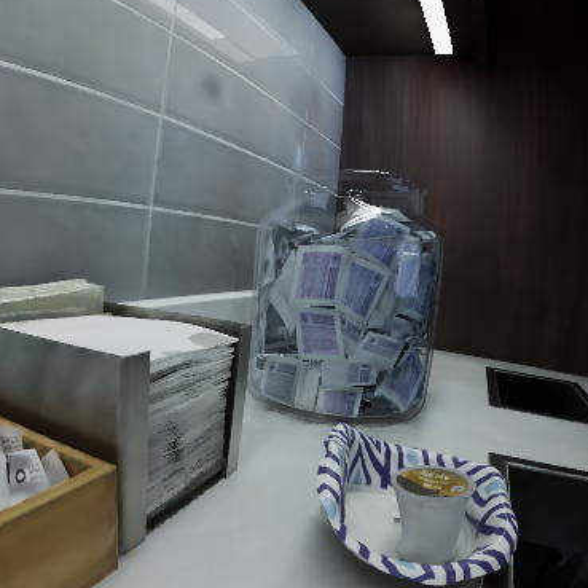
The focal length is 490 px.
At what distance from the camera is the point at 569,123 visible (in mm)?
853

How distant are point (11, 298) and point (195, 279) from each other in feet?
0.983

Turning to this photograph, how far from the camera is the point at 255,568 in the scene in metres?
0.227

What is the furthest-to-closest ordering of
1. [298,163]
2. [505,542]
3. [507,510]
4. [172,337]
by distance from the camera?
[298,163] > [172,337] > [507,510] > [505,542]

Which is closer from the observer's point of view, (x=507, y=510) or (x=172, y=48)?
(x=507, y=510)

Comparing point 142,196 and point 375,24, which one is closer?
point 142,196

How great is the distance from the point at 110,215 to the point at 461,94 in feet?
2.652

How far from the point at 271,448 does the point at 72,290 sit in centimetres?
21.0

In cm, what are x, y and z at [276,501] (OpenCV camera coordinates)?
(-0.9, 13.8, 30.5)

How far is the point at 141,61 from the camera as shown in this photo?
0.440 m

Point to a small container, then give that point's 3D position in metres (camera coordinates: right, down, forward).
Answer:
[424,523], at (0.073, 0.119, 0.233)

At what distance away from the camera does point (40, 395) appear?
0.751 feet

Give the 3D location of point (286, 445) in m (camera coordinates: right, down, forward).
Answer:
(-0.005, 0.131, 0.407)

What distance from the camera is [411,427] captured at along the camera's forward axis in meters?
0.486

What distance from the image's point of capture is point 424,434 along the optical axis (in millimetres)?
470

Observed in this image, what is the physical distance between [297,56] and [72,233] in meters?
0.568

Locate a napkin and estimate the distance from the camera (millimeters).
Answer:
[144,332], 301 millimeters

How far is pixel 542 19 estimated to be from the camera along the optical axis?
85.1 centimetres

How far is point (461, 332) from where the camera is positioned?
962 mm
